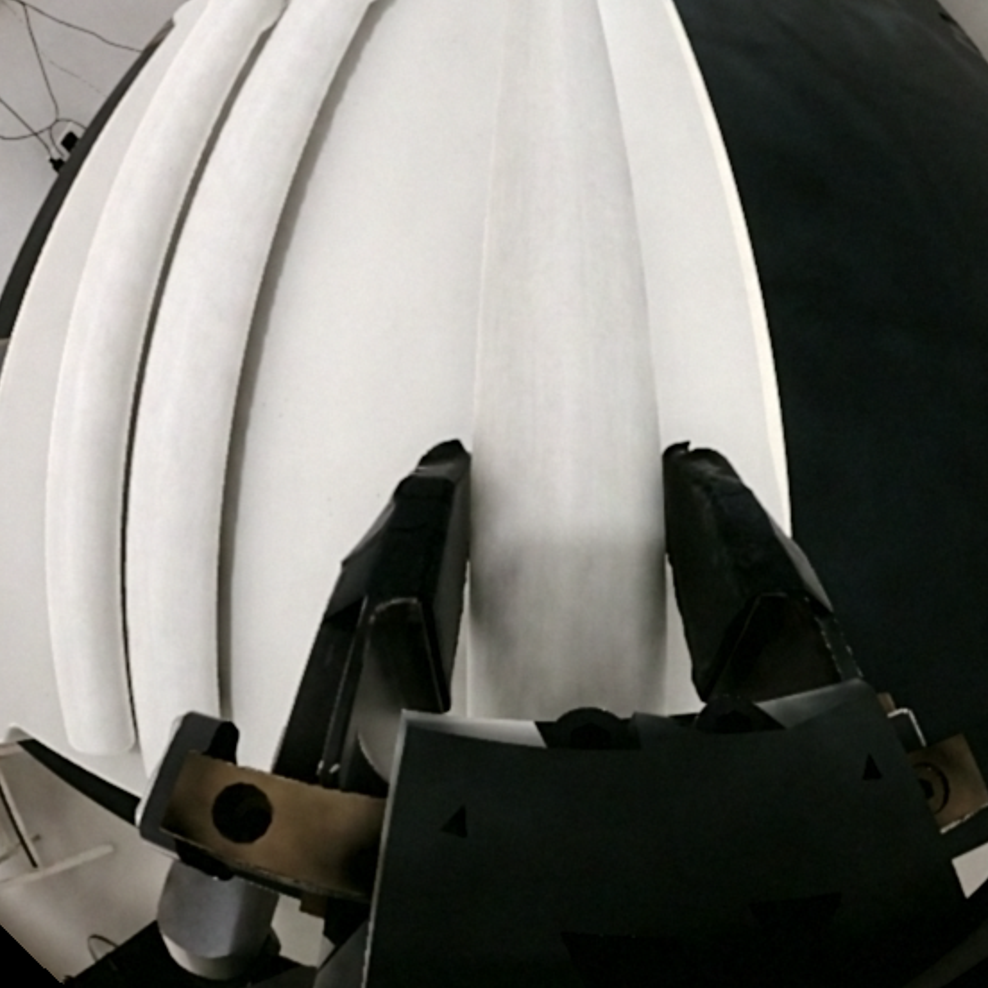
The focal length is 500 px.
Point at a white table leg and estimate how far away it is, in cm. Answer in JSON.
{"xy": [607, 613], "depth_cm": 7.8}
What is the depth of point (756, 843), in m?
0.019
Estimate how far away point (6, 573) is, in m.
0.137
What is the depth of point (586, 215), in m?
0.095
